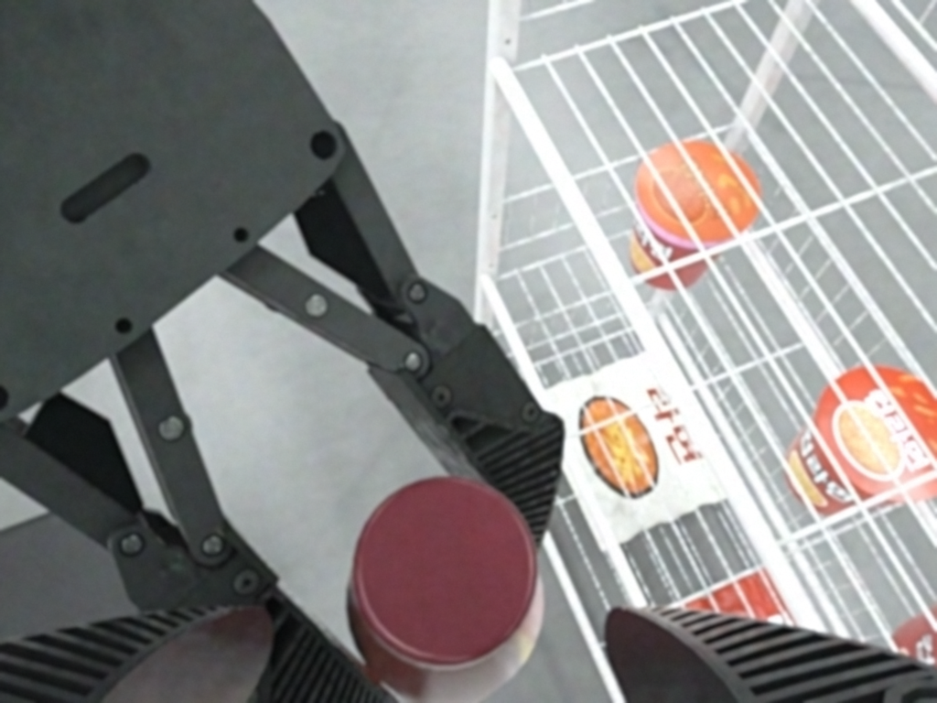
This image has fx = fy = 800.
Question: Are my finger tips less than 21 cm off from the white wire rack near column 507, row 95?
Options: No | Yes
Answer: No

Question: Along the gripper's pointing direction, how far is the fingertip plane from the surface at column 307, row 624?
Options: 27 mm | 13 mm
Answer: 27 mm

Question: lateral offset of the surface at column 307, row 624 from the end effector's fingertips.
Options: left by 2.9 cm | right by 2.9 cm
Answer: left by 2.9 cm

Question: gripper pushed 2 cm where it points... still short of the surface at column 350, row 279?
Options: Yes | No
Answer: Yes

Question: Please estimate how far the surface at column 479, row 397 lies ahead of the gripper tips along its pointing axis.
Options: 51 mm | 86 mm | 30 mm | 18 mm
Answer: 51 mm

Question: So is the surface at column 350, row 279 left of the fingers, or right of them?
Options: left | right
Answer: left

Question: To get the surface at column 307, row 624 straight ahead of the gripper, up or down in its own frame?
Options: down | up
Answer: down

